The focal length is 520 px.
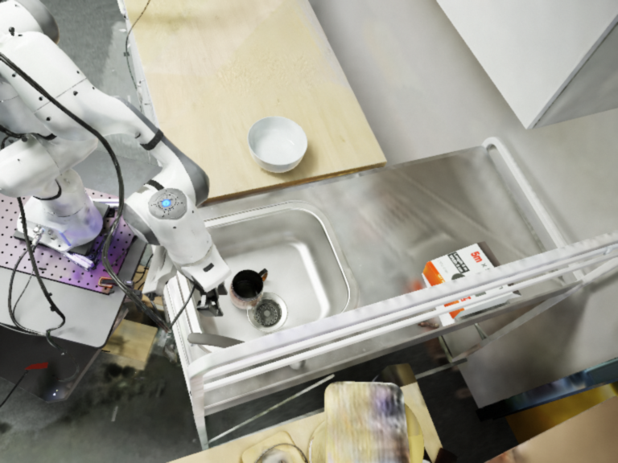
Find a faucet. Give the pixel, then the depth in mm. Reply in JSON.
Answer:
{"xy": [204, 337], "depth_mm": 1143}

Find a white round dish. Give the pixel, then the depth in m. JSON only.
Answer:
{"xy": [278, 138], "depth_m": 1.590}

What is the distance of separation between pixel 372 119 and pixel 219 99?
1013 millimetres

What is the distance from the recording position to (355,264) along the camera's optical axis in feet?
4.752

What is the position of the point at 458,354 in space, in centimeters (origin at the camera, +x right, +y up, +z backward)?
(66.0, -54.6, -229.2)

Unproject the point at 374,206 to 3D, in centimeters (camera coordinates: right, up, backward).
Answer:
(19.6, 7.3, -155.0)

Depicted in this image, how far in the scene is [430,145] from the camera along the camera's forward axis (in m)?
2.065

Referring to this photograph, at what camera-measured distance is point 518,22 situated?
1.087 m

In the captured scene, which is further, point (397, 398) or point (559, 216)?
point (559, 216)

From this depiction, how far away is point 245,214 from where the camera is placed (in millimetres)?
1461

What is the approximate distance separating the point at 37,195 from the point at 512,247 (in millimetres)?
1304

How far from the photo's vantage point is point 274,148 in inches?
61.79

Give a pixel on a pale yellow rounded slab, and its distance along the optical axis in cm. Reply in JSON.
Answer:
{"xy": [256, 449], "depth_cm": 116.8}

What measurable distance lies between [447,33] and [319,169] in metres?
0.705

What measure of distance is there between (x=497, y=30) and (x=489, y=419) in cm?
161.9

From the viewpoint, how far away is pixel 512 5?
3.572 ft

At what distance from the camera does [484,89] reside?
5.575 ft

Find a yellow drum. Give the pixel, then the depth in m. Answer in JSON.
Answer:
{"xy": [416, 432], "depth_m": 0.976}

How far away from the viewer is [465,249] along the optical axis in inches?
56.47

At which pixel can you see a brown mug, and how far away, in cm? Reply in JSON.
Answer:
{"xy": [245, 284], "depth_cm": 151.8}

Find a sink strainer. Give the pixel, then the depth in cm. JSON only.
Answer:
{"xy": [270, 314], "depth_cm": 152.6}

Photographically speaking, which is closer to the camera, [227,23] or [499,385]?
[227,23]

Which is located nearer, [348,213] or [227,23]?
[348,213]
